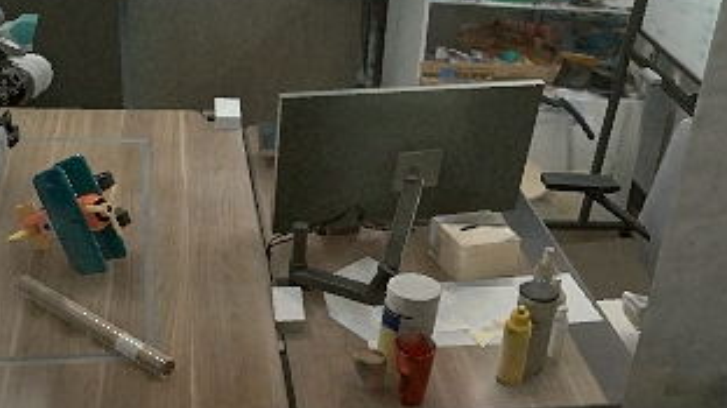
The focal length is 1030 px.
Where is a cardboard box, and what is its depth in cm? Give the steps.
Position in the image: (481, 262)
Edge pixels: (429, 251), (519, 240)
Apparent span = √((519 - 429)² + (251 - 240)²) = 91 px
Actual span ≈ 23.4 cm
Depth = focal length · actual span / apparent span = 1030 · 23.4 / 91 = 264.9 cm
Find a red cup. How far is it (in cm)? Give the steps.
Position in the image: (411, 374)
Edge pixels: (415, 331), (415, 407)
Apparent span = 407 - 331 = 76 px
Actual span ≈ 15.1 cm
Depth = focal length · actual span / apparent span = 1030 · 15.1 / 76 = 204.6 cm
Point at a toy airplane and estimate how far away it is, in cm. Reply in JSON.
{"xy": [80, 204], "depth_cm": 223.3}
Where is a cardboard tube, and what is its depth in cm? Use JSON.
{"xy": [75, 315], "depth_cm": 211.4}
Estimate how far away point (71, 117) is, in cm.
302.1
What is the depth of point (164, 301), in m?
2.244
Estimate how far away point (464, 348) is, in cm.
227.5
